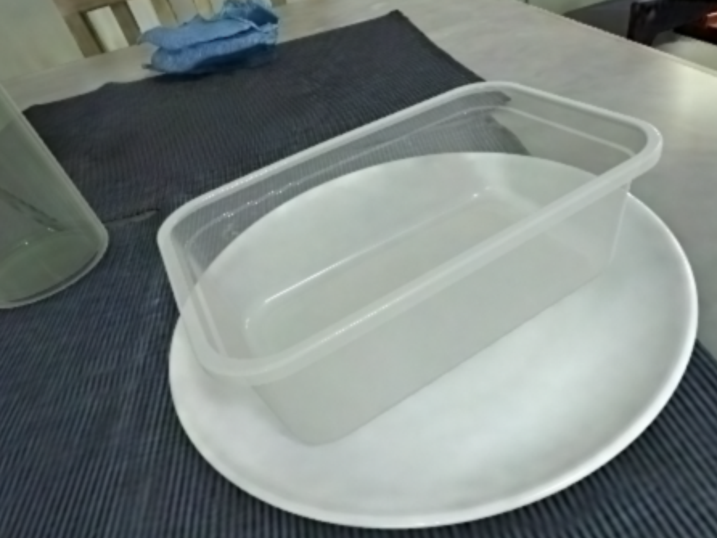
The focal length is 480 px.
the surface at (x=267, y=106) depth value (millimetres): 456
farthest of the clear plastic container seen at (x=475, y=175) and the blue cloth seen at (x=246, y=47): blue cloth
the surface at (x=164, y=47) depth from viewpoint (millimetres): 548
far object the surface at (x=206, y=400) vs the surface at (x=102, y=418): surface at (x=102, y=418)
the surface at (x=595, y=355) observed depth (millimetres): 153
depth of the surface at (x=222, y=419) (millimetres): 163
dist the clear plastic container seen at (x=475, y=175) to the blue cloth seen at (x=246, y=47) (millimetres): 383
